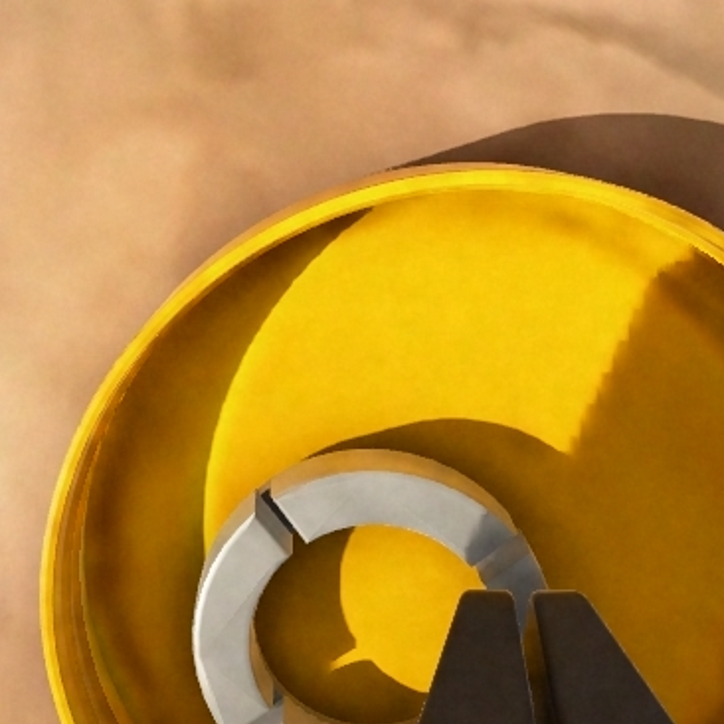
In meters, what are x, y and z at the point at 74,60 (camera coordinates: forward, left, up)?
(0.144, 0.031, 0.032)

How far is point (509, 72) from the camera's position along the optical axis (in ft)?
0.481

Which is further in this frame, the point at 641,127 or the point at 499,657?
the point at 641,127

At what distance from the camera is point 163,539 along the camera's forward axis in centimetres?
15.4

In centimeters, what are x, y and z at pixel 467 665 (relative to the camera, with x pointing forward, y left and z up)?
(9.8, -0.8, -2.2)

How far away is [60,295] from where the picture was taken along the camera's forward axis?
0.150m

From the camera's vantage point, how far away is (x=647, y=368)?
15.3 centimetres

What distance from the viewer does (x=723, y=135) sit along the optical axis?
0.150 metres

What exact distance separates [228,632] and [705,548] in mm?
56

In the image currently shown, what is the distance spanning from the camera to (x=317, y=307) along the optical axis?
0.489 ft

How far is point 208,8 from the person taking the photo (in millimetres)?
144

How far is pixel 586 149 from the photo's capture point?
0.149m

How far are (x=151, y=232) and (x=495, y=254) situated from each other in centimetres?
3.8

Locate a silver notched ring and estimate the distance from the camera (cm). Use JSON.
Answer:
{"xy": [453, 521], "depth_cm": 14.4}
